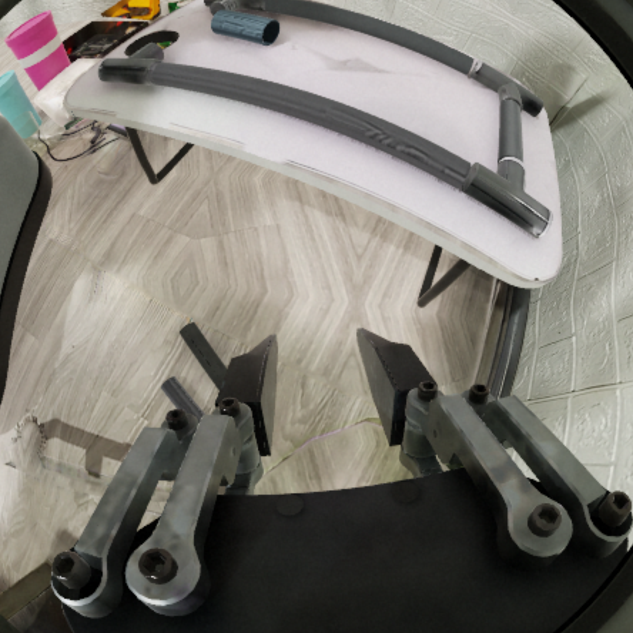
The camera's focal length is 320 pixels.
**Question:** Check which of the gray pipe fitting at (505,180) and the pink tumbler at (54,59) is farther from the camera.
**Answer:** the pink tumbler

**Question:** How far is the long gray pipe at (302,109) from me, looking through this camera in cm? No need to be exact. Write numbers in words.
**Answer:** twenty-three centimetres

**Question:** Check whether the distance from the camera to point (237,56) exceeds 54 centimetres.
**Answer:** nope

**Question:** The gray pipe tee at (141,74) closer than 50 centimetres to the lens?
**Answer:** yep

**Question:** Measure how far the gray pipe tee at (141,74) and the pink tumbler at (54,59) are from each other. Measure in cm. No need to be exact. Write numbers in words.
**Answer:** sixty centimetres

